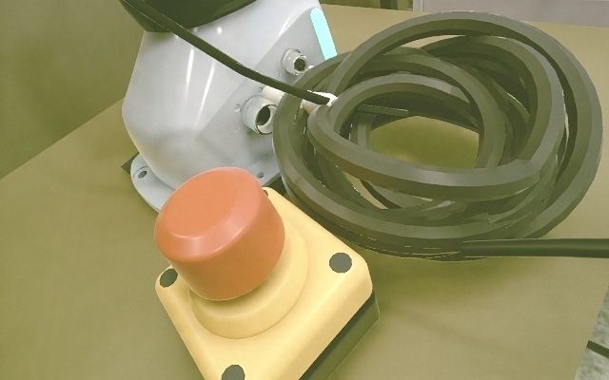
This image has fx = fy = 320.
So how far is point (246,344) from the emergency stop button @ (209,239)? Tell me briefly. Roughly 1.8 in in a straight line.
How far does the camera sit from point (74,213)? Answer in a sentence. Point (74,213) sits about 11.2 in away.
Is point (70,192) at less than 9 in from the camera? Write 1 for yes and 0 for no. 0
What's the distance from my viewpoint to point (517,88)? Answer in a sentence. I'd estimate 7.0 in.
